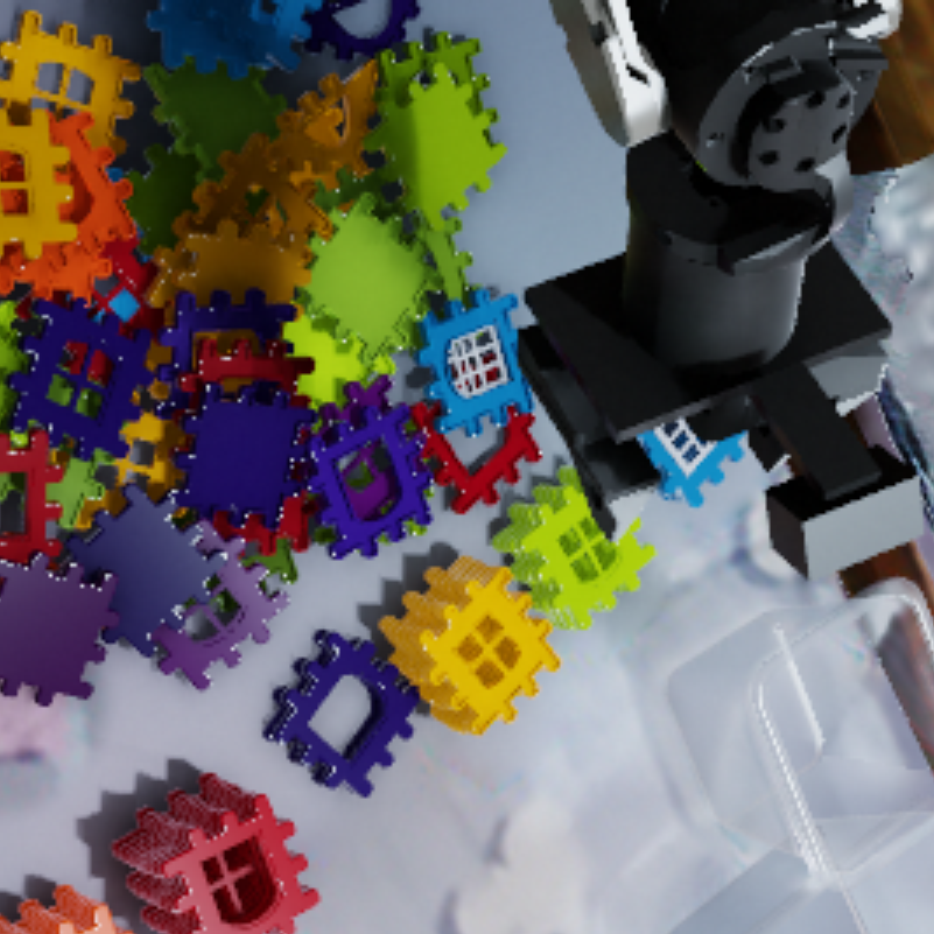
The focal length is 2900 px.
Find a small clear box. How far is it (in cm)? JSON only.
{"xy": [869, 669], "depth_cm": 123.6}
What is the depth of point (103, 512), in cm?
105.8
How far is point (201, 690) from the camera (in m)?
1.094
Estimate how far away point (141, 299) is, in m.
1.071
